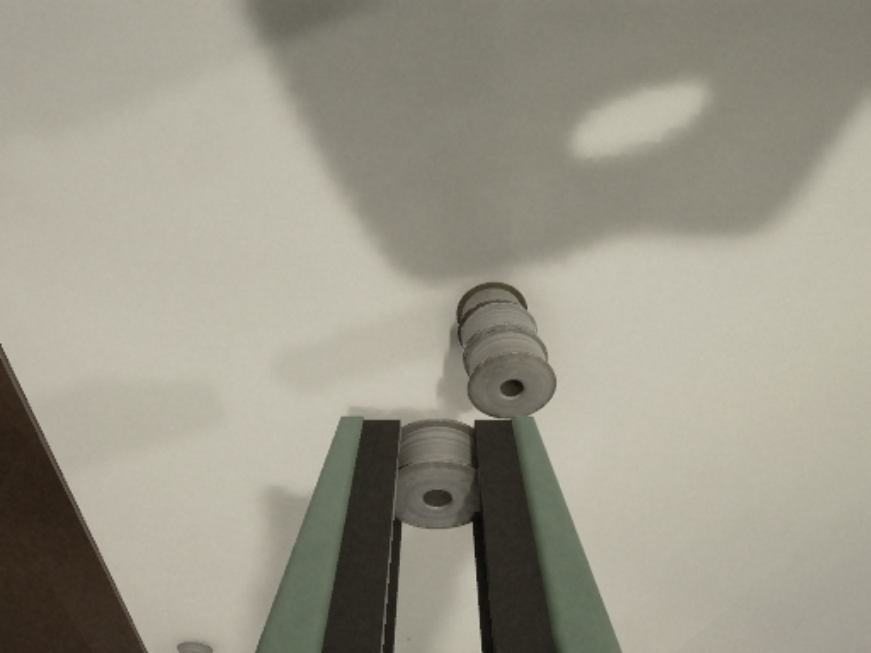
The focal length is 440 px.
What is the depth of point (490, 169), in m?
0.115
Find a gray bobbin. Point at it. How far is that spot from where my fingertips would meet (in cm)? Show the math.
Where the fingertips would meet: pixel (437, 462), depth ~ 9.3 cm
Gray bobbin: pixel (507, 312), depth ~ 11.9 cm
Ahead = object depth - fingertip depth = 11.9 - 9.3 = 2.6 cm
Right of the fingertips ~ 1.9 cm
Down from the fingertips ~ -3.2 cm
Distance = sqrt(ahead**2 + right**2 + down**2) = sqrt(2.6**2 + 1.9**2 + (-3.2)**2) = 4.5 cm
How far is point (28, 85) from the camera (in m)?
0.104
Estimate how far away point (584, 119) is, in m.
0.108
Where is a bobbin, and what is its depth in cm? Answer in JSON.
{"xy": [492, 295], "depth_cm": 12.9}
